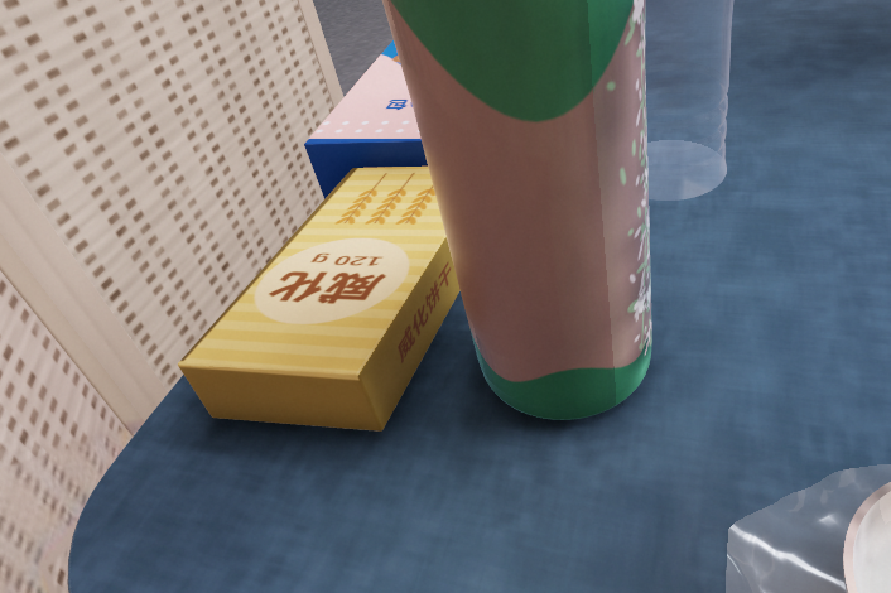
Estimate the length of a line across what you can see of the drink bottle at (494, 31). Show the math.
True span: about 5.8 cm
Edge pixels: (391, 33), (644, 29)
Span in the image = sqrt((644 - 391)^2 + (33 - 29)^2) = 253 px
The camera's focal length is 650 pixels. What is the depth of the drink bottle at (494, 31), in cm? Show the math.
Depth = focal length * true span / span in the image = 650 * 5.8 / 253 = 14.9 cm
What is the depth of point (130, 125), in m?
0.592
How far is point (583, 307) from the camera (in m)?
0.180
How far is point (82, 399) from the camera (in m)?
0.525
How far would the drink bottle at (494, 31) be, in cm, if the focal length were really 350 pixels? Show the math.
Depth = focal length * true span / span in the image = 350 * 5.8 / 253 = 8.0 cm
